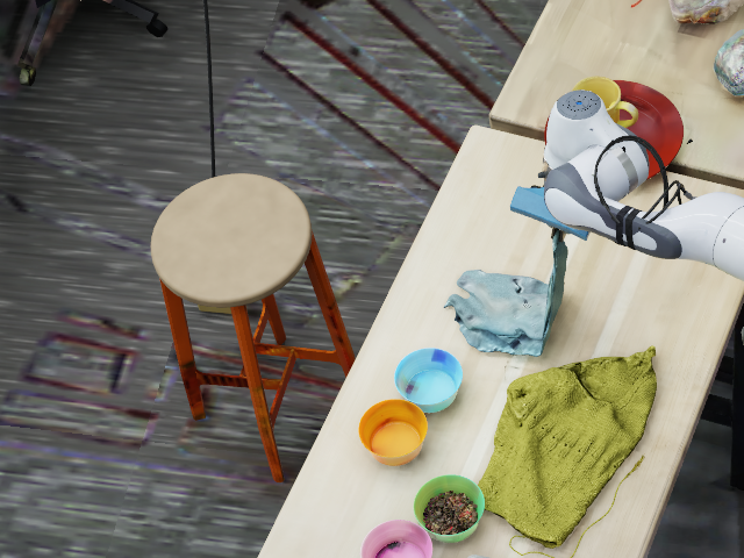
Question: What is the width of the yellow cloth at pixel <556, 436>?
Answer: 24 cm.

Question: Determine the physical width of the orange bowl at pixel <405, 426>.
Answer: 11 cm.

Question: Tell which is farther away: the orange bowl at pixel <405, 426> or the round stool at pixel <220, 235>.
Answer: The round stool.

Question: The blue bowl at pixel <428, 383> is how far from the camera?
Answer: 364 cm.

